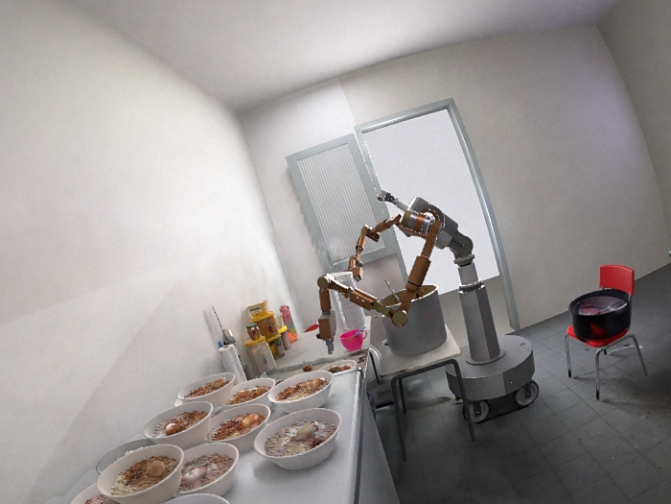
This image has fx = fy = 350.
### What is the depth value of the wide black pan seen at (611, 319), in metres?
1.38 m

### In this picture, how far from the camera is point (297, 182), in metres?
2.88 m

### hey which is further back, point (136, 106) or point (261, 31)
Point (261, 31)

